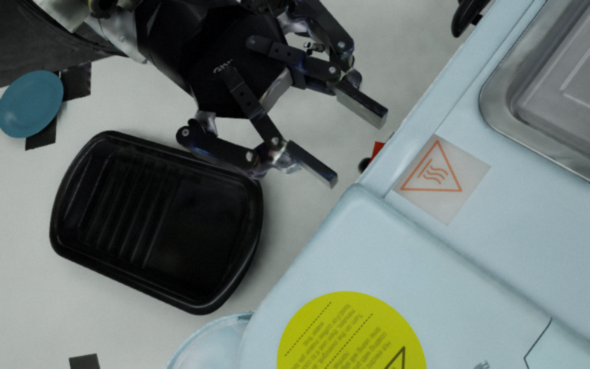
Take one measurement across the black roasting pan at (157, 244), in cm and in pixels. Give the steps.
Actual size ≈ 15.4 cm
Edge pixels: (129, 287), (185, 151)
Size in the image = sqrt((185 - 129)^2 + (287 - 151)^2) = 147 px
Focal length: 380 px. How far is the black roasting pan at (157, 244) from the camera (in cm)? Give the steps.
Depth = focal length * actual size / size in the image = 380 * 15.4 / 147 = 39.8 cm
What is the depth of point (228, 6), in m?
0.255
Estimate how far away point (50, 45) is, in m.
1.628
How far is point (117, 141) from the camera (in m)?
0.444
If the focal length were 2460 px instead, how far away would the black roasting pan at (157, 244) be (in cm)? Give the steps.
Depth = focal length * actual size / size in the image = 2460 * 15.4 / 147 = 257.7 cm
